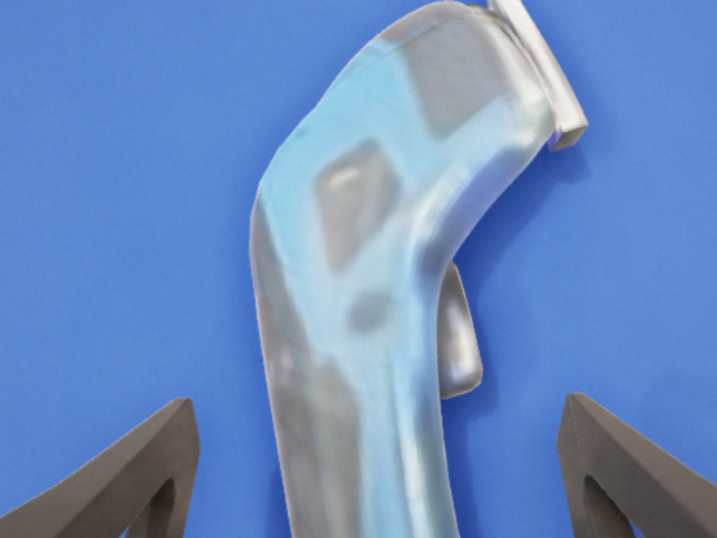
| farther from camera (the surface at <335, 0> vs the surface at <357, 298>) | the surface at <335, 0> |
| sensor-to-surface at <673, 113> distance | 7.0 inches |
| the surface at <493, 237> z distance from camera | 6.6 inches |
